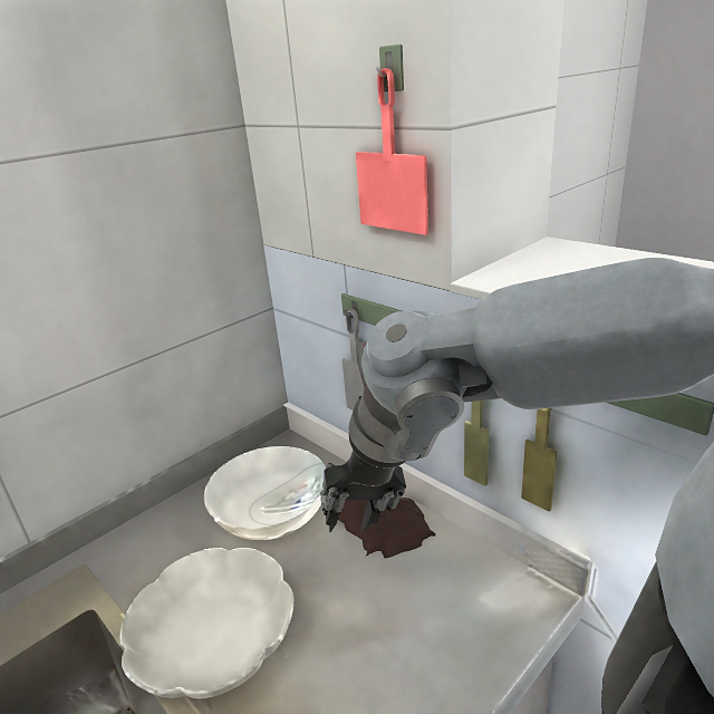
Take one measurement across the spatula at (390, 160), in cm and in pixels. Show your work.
Actual span ≈ 17.7 cm
Opposite edges: (389, 69), (392, 229)
Span in pixels = √((392 − 389)² + (229 − 69)²) = 160 px
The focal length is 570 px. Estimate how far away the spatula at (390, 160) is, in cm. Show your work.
Depth = focal length × actual span / span in pixels = 570 × 17.7 / 160 = 63.1 cm
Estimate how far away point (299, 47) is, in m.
0.726
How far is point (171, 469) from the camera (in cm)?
93.7
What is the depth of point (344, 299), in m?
0.846
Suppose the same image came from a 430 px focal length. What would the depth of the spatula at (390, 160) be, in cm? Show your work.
Depth = focal length × actual span / span in pixels = 430 × 17.7 / 160 = 47.6 cm
